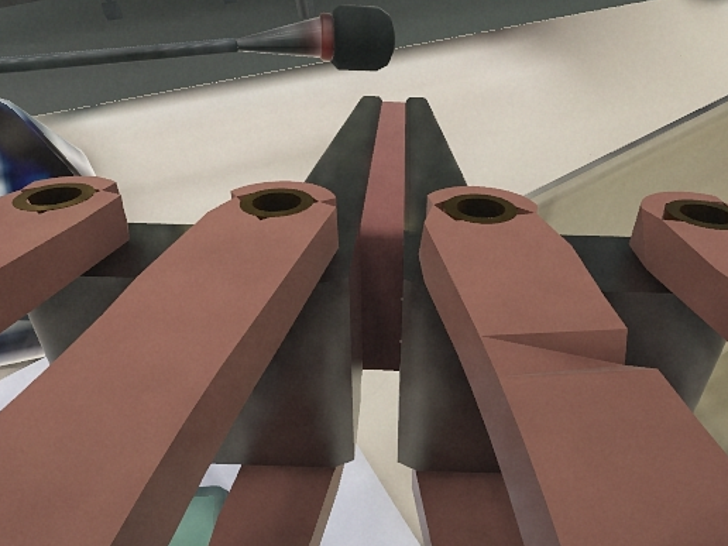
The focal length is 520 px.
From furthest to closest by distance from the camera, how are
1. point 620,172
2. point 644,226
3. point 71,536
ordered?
point 620,172 > point 644,226 > point 71,536

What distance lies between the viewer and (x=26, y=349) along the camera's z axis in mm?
264

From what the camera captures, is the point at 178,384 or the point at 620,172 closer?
the point at 178,384

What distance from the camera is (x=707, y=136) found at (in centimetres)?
18.1

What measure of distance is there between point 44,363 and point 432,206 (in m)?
0.276

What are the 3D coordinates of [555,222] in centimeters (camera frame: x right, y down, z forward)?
(6.4, -1.7, 17.2)

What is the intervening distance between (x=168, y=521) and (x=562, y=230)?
178mm

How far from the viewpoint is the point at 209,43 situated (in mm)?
241

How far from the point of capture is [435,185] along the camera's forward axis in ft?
0.199

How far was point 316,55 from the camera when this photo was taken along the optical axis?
0.840 ft

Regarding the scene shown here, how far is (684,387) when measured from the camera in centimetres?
4.4

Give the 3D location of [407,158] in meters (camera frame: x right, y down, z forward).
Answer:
(0.006, -0.015, 0.071)

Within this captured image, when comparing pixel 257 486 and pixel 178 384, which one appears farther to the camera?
pixel 257 486

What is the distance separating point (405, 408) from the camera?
1.91 inches

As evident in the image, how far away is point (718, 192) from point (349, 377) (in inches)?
9.94

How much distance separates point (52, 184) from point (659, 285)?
0.170ft

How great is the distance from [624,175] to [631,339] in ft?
0.492

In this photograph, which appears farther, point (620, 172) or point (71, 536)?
point (620, 172)

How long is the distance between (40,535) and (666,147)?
0.197 meters

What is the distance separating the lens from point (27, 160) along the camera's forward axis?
287 millimetres

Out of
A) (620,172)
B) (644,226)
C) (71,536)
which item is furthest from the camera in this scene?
(620,172)

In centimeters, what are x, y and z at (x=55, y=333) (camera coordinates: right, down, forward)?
(-2.6, 0.5, 4.6)

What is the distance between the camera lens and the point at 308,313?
0.141 feet
